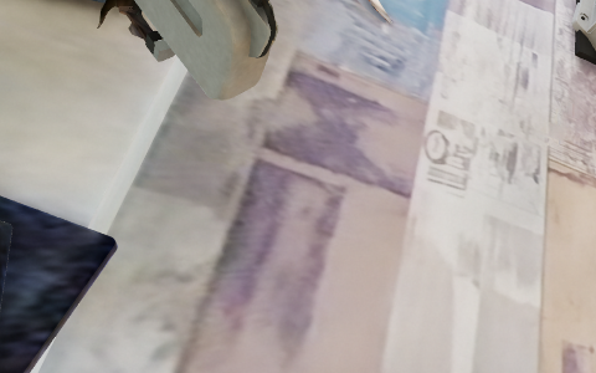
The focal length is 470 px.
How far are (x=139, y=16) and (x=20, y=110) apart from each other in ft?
0.40

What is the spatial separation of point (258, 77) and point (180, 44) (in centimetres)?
5.2

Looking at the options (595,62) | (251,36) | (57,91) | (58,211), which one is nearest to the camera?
(251,36)

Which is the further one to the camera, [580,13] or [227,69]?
[580,13]

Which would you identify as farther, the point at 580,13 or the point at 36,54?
the point at 580,13

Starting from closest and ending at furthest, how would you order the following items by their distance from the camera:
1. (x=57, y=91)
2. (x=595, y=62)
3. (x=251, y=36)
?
(x=251, y=36), (x=57, y=91), (x=595, y=62)

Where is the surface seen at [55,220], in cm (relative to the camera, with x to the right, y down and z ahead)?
(-16.9, 2.5, 35.3)

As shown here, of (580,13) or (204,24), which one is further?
(580,13)

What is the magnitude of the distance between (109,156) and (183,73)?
0.461 feet

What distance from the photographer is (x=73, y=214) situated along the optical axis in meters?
0.38

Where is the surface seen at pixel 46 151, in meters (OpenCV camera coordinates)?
(-0.193, -0.026, 0.393)

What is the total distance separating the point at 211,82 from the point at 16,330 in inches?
7.97

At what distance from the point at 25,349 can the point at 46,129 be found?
0.566ft

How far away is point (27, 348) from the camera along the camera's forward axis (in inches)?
12.44

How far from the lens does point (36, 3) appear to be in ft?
1.46

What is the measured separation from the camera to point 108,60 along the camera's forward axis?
0.44m

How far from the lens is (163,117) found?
0.48 m

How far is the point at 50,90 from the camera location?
41.5 centimetres

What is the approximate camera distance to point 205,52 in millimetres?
297

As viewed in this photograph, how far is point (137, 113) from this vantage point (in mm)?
422

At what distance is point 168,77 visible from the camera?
454mm

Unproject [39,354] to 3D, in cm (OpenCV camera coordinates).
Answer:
(-16.7, 11.1, 32.2)

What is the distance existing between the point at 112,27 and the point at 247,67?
0.21 metres
